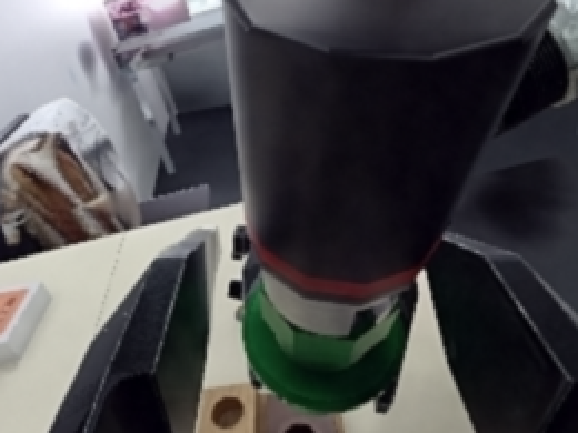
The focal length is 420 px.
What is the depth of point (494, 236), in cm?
149.5
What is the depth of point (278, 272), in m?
0.07
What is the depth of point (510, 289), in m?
0.07
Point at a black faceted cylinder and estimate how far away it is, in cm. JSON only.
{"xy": [390, 156], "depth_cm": 4.3}
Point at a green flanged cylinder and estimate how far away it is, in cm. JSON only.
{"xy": [356, 380], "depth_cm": 10.4}
